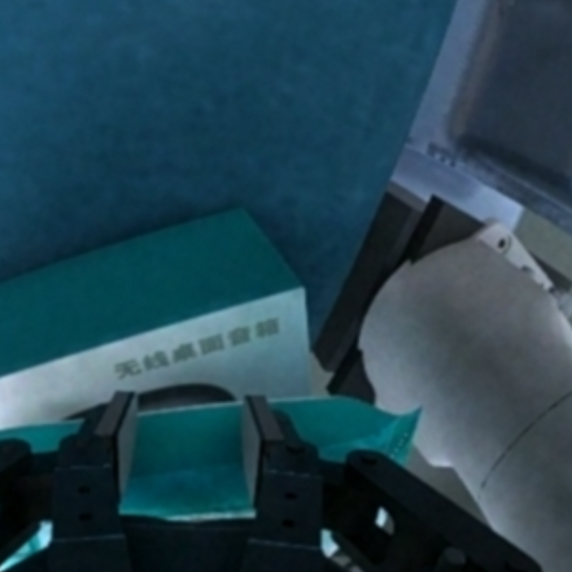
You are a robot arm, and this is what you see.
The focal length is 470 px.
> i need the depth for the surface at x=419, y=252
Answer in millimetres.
Somewhere near 314 mm.
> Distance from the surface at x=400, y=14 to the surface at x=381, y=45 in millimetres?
Just about 24 mm.
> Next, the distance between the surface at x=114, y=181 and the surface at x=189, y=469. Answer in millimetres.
About 162 mm, straight-line.
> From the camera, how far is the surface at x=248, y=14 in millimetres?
217 mm or so.
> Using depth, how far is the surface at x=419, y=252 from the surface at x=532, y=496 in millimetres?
Around 171 mm, point to point.
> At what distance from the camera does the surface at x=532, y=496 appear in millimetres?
Close to 200 mm.
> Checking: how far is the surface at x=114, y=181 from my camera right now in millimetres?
I'd say 235 mm.
